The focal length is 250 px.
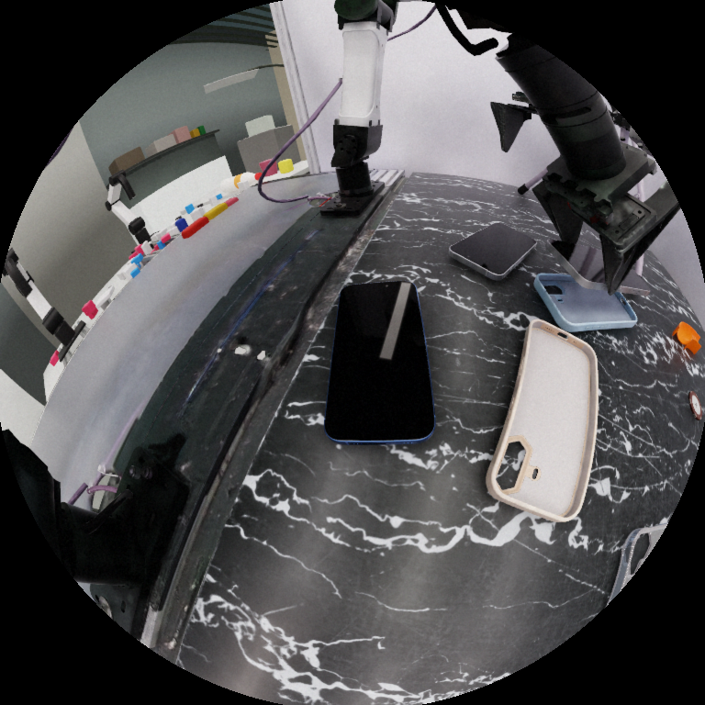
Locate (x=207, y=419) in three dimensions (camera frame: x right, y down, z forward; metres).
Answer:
(-0.122, 0.056, 0.177)

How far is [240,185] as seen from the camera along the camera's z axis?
2.297 feet

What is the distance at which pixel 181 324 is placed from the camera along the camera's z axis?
26.0cm

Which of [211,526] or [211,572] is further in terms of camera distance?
[211,526]

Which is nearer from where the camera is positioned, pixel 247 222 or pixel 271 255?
pixel 271 255

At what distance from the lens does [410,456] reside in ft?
0.461

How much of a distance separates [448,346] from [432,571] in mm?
159

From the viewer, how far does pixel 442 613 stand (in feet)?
0.250

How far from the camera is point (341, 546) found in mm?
112

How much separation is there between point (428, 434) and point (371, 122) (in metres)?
0.436

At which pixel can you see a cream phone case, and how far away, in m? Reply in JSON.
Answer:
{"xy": [549, 437], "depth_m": 0.123}

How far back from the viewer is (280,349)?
0.735ft

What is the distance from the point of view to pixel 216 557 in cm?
10.8

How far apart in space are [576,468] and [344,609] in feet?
0.560

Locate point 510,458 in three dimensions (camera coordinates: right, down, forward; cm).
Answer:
(10.1, 6.8, 12.6)

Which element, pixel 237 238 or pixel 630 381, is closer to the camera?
pixel 630 381

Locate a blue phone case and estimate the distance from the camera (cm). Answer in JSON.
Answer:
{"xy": [581, 304], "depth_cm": 18.3}

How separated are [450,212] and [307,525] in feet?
1.431

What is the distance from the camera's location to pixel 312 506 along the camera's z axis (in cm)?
12.9
